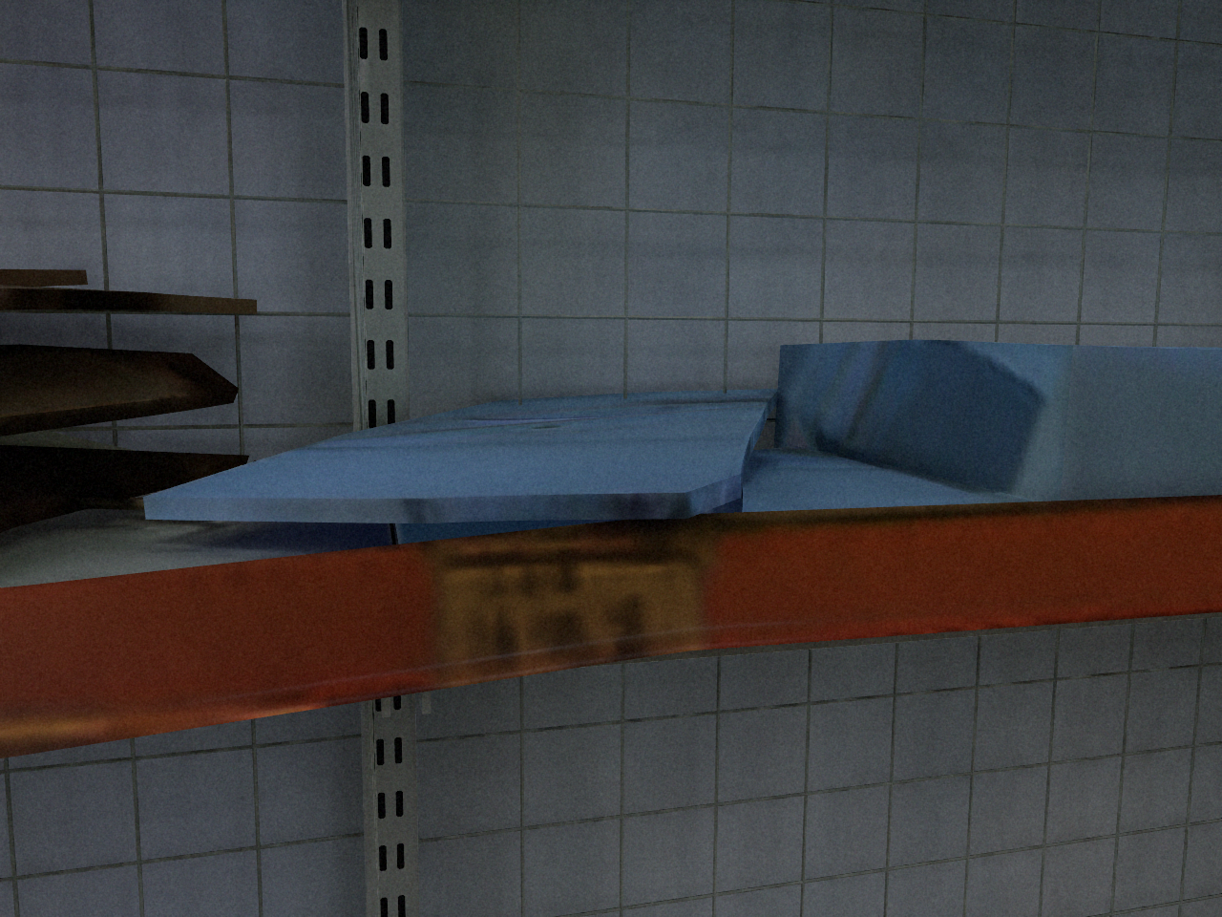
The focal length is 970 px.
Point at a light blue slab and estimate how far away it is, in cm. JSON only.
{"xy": [537, 478], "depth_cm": 32.9}
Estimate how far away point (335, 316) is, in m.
0.578
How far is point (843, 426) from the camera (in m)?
0.541
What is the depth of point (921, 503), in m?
0.362
